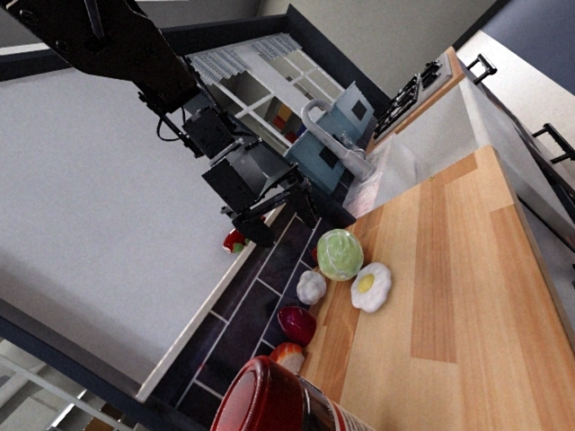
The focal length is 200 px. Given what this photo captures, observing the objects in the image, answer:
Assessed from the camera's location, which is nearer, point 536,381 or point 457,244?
point 536,381

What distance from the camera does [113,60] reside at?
4.60 inches

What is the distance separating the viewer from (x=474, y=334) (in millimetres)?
120

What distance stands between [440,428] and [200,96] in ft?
1.458

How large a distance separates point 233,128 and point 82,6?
0.328 feet

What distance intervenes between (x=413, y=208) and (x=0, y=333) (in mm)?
395

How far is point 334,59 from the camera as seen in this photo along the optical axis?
754mm

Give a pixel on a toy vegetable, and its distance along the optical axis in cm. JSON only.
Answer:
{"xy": [295, 329], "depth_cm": 24.3}

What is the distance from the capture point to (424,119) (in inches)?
19.20

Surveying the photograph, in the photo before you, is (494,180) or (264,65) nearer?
(494,180)

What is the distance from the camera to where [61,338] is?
17.9 centimetres

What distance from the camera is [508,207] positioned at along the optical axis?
0.152m

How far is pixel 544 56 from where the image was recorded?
1082mm

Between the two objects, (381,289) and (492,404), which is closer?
(492,404)

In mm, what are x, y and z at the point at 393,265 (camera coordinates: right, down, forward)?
(114, 53, 213)

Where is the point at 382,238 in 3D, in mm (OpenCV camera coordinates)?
(125, 30, 263)

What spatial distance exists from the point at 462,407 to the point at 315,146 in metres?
0.447

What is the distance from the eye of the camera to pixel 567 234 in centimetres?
23.2

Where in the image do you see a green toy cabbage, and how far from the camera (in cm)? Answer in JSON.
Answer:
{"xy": [340, 245], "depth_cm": 23.6}
